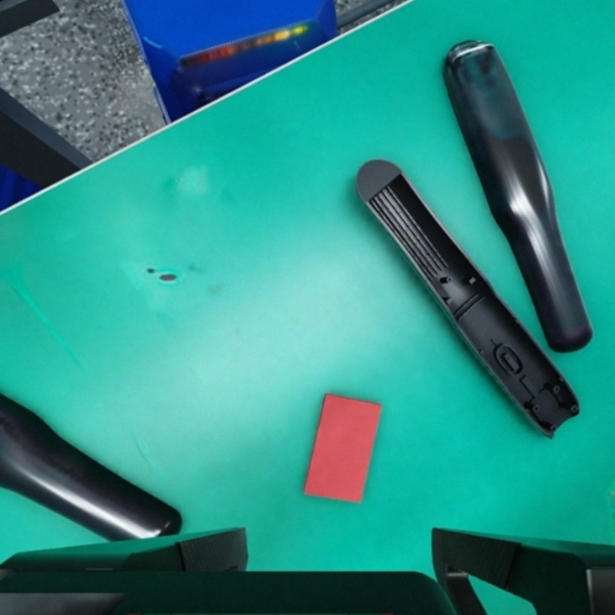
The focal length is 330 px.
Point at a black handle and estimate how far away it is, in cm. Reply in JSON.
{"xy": [532, 216], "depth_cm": 22.6}
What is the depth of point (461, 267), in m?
0.227
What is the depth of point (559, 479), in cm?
24.9
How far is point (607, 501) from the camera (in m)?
0.255
